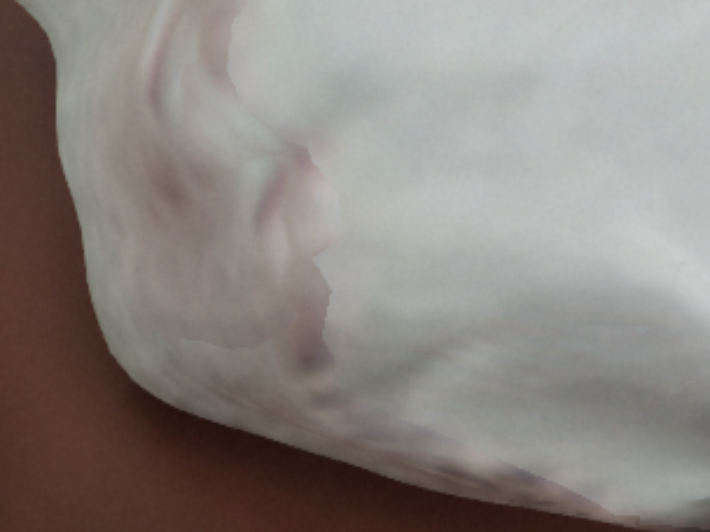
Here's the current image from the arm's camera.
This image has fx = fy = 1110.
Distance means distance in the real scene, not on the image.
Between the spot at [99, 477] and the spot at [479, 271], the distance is 9 cm.
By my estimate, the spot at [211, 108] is 11 cm from the camera.
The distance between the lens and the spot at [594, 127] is 10 cm.
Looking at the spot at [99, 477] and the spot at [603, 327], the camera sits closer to the spot at [603, 327].
